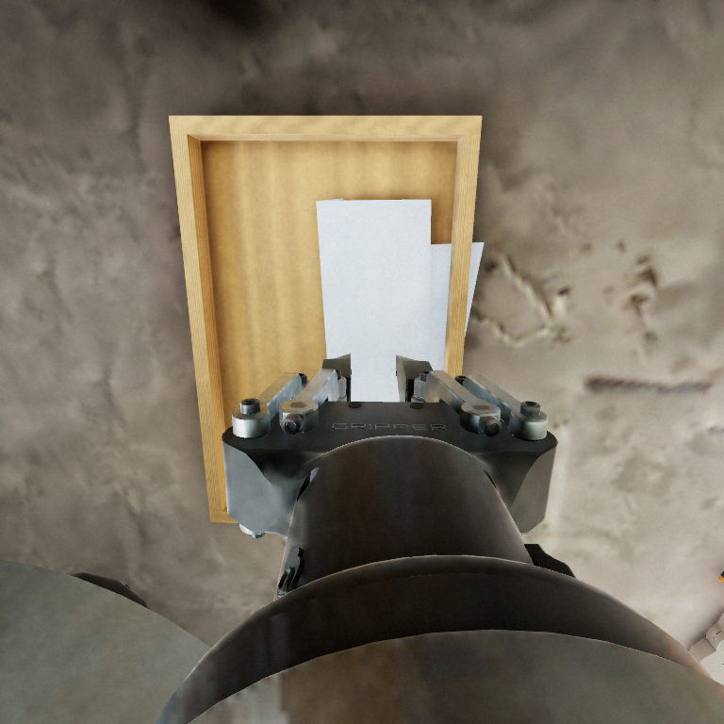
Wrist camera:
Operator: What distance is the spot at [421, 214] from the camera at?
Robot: Approximately 23.4 centimeters
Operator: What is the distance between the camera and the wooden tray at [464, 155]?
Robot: Approximately 21.4 centimeters
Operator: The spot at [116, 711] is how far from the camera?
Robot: Approximately 19.9 centimeters
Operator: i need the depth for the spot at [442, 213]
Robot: Approximately 23.8 centimeters
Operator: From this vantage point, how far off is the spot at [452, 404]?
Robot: Approximately 14.1 centimeters
